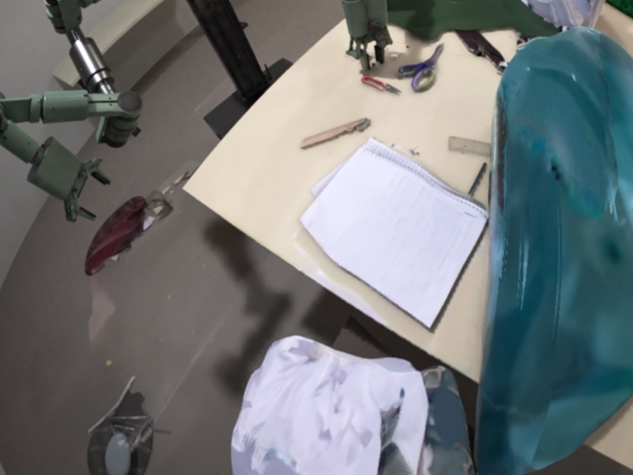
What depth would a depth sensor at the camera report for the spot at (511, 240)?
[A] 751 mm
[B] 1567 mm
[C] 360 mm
C
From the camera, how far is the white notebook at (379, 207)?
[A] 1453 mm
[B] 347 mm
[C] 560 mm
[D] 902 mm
C
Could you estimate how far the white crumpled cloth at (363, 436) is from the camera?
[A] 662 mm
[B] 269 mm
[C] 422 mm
C
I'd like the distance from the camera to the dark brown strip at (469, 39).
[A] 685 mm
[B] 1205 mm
A
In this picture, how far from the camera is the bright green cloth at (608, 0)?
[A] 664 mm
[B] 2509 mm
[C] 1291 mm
A
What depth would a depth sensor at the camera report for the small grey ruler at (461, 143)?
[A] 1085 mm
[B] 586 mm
B
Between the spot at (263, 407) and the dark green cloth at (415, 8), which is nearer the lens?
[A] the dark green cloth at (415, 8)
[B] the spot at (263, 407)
B
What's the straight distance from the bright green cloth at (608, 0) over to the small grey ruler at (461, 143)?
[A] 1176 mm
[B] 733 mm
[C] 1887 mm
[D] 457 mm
A
